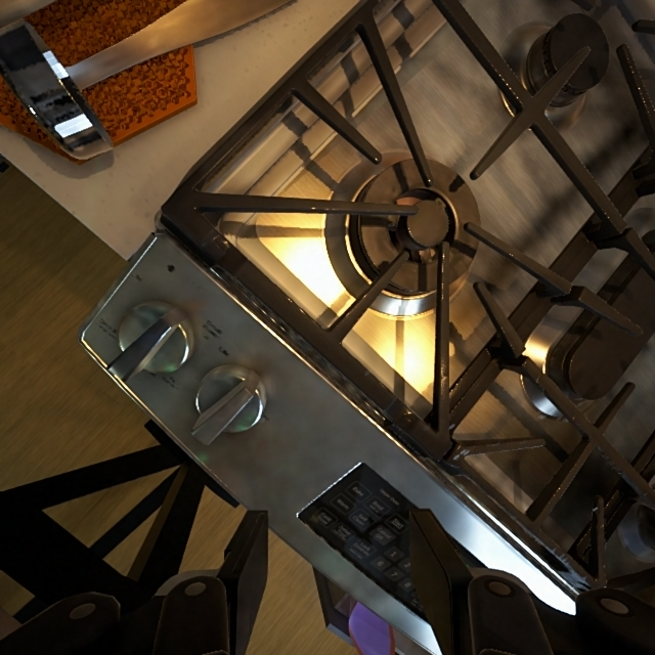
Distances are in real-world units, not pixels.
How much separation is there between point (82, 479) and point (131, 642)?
0.56m

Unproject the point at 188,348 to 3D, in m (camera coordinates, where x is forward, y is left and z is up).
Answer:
(0.238, 0.098, -0.015)

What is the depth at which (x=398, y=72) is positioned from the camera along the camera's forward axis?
32.2cm

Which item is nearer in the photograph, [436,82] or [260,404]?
[260,404]

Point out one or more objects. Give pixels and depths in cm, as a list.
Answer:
- orange slab [125, 100]: 24.2 cm
- shiny rounded utensil [25, 74]: 17.3 cm
- range knob [241, 394]: 22.4 cm

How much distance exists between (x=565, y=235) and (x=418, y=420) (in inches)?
11.03

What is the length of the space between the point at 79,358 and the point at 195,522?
661 millimetres

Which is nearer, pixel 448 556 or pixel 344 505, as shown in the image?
pixel 448 556

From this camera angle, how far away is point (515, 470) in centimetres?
37.4

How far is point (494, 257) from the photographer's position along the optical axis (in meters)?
0.35

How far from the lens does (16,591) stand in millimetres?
1045

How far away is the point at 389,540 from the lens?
0.31 meters

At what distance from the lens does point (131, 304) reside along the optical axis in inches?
9.49

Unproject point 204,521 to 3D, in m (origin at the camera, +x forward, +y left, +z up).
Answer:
(1.155, 0.422, -0.664)

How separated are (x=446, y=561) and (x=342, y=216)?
276 millimetres

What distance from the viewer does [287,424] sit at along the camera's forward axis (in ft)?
0.88

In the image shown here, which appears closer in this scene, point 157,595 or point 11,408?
point 157,595

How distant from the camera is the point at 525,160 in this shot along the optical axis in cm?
35.6
